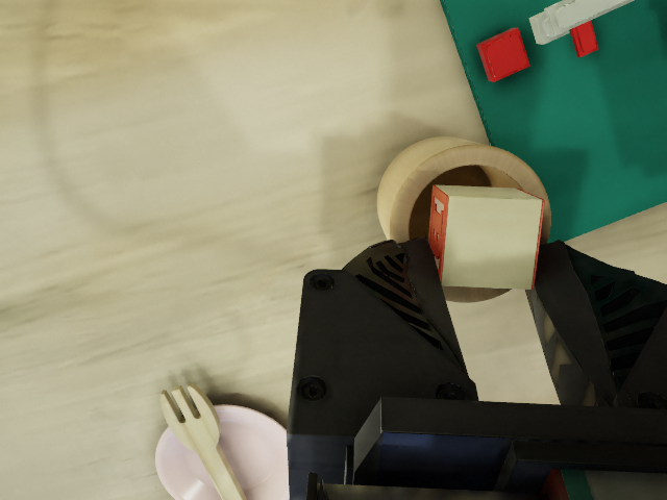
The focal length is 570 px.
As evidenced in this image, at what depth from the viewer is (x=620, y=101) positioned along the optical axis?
0.24 metres

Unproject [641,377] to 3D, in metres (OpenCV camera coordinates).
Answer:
(0.070, 0.029, 0.129)

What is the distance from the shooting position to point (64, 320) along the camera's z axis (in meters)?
0.29

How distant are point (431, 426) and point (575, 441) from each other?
25mm

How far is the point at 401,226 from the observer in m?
0.20

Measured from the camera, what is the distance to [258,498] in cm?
32.4

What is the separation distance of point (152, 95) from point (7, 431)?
0.21m

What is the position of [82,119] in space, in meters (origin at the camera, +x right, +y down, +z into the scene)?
(-0.110, -0.058, 0.252)

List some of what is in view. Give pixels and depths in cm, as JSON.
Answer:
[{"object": "wooden fork", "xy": [192, 430], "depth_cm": 29.4}, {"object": "letter block", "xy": [496, 224], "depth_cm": 17.7}]

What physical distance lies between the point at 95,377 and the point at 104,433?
0.122 ft

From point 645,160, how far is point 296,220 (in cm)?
15.9

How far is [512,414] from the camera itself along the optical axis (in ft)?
0.34

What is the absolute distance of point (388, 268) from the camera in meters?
0.18

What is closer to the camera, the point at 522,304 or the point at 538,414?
the point at 538,414

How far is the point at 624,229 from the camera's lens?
270mm

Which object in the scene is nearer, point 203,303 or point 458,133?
point 458,133

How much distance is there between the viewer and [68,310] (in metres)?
0.29

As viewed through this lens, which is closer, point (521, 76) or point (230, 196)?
point (521, 76)
